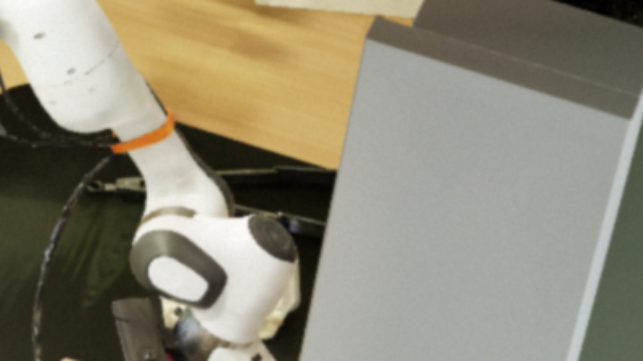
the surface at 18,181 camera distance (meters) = 4.9
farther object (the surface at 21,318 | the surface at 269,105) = surface at 269,105
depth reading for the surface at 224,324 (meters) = 4.3
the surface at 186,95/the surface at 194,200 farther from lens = surface at 186,95
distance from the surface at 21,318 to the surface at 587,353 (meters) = 2.2
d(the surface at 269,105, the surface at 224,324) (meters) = 1.9
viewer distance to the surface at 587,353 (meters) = 2.6
